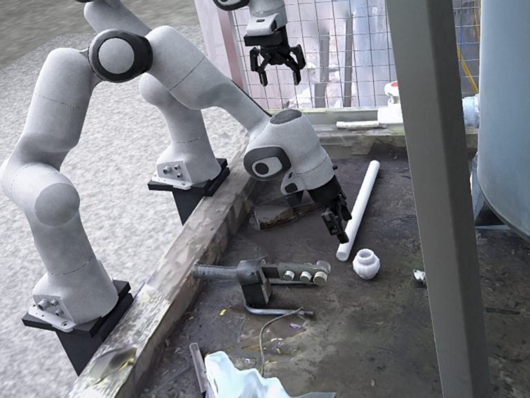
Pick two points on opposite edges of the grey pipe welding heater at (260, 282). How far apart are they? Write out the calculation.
Actual span ≈ 13.1 cm
Endpoints: (260, 260), (260, 314)
Span in the image = 314 − 260 = 54 px
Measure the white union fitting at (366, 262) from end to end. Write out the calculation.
Actual span ≈ 6.5 cm
Endpoints: (359, 275), (373, 253)
Span in the image = √((373 − 359)² + (275 − 253)²) = 26 px
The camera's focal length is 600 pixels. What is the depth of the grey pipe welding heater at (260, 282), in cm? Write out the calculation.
Depth = focal length × actual span / span in the image = 600 × 13.1 / 54 = 145.6 cm
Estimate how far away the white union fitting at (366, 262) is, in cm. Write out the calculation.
Depth = focal length × actual span / span in the image = 600 × 6.5 / 26 = 150.0 cm
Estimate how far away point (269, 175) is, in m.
1.346
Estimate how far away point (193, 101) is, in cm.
127.9
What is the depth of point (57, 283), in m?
1.357
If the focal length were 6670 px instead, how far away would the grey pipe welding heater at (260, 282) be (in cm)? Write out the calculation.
Depth = focal length × actual span / span in the image = 6670 × 13.1 / 54 = 1618.1 cm
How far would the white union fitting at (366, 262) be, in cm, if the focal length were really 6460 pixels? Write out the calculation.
Depth = focal length × actual span / span in the image = 6460 × 6.5 / 26 = 1615.0 cm
